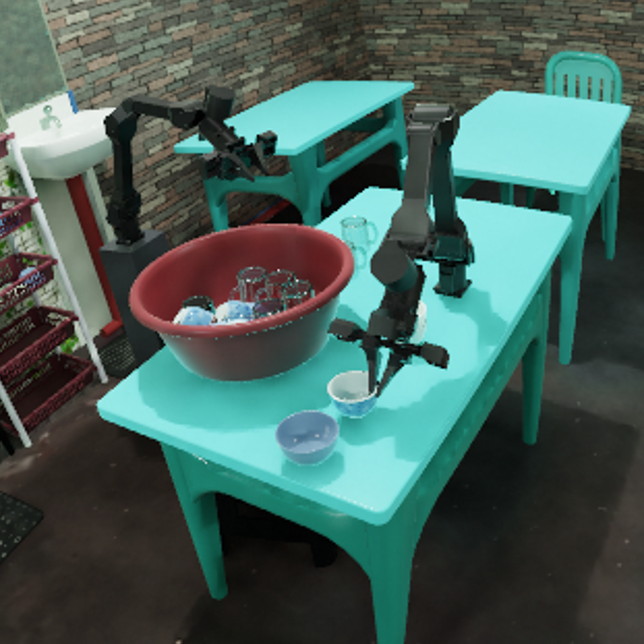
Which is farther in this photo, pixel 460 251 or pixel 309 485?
pixel 460 251

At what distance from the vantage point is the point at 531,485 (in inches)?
70.77

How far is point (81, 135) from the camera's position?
2118 mm

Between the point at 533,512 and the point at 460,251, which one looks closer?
the point at 460,251

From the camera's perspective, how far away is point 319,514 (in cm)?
112.7

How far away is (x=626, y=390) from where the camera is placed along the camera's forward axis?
210.9 cm

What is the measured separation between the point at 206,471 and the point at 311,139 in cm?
157.0

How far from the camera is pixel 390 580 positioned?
111.1cm

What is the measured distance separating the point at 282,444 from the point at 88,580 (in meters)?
1.002

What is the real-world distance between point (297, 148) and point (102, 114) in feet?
2.436

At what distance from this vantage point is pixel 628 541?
1.589m

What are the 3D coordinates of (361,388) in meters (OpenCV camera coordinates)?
(0.064, 0.106, 1.080)

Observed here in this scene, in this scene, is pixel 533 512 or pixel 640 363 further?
pixel 640 363

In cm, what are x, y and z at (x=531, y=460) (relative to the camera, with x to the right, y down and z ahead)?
(62.3, 38.1, 188.1)

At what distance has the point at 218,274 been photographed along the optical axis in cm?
140.4

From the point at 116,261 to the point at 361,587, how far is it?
110.1 centimetres

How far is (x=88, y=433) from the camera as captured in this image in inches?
86.85
